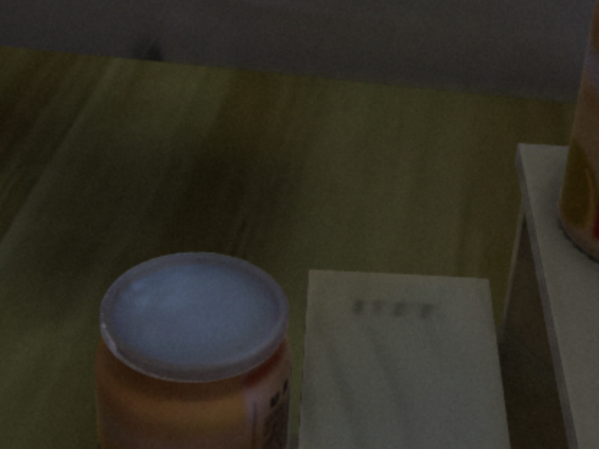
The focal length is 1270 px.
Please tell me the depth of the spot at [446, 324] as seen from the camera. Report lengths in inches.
18.3
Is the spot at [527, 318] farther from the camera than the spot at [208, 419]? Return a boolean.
true
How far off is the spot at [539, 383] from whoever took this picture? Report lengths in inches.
18.9
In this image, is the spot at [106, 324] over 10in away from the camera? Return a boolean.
true
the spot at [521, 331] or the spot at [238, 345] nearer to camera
spot at [238, 345]
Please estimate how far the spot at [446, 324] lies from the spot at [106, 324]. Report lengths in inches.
5.1
